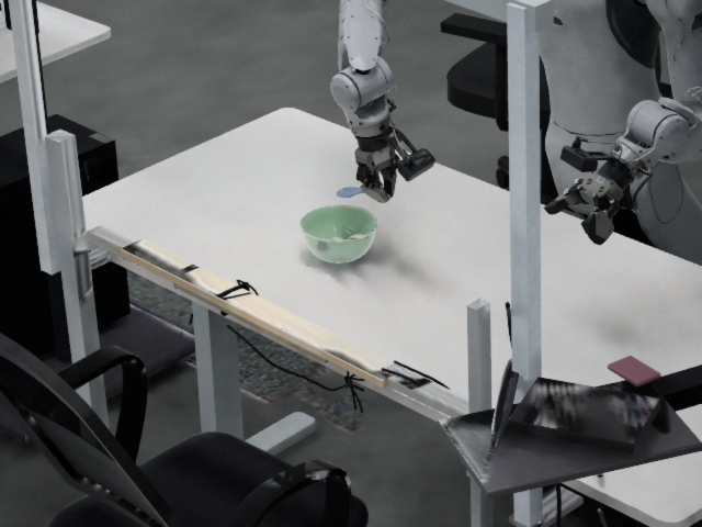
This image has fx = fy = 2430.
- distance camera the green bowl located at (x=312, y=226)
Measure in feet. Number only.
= 15.6
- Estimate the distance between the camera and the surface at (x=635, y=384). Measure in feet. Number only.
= 12.3
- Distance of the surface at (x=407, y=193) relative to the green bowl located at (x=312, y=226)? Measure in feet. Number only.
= 1.0
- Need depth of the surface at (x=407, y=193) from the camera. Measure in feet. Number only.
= 16.3
